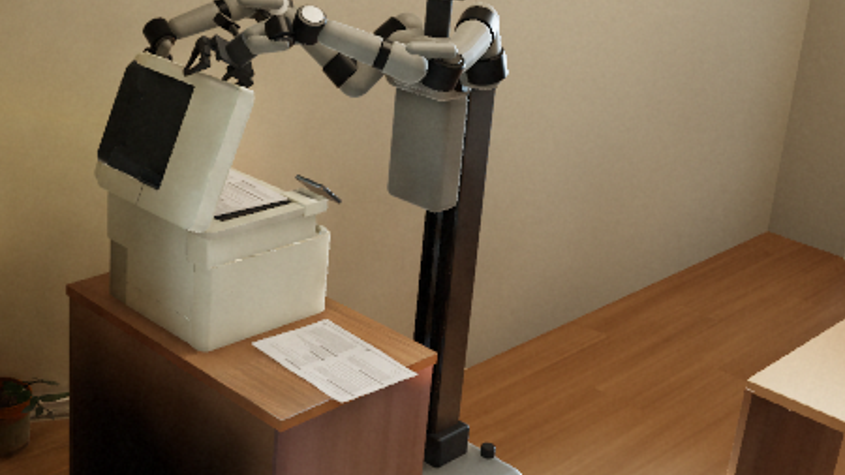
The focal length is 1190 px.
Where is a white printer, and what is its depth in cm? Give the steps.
Location: (153, 137)
Endpoints: (94, 175), (328, 253)
Span in the image = √((328 − 94)² + (253 − 175)²) = 247 px
Real span ≈ 54.2 cm
Depth = focal length × real span / span in the image = 1190 × 54.2 / 247 = 261.1 cm
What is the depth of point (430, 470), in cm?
310.1
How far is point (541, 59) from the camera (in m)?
3.88
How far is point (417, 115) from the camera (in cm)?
279.4
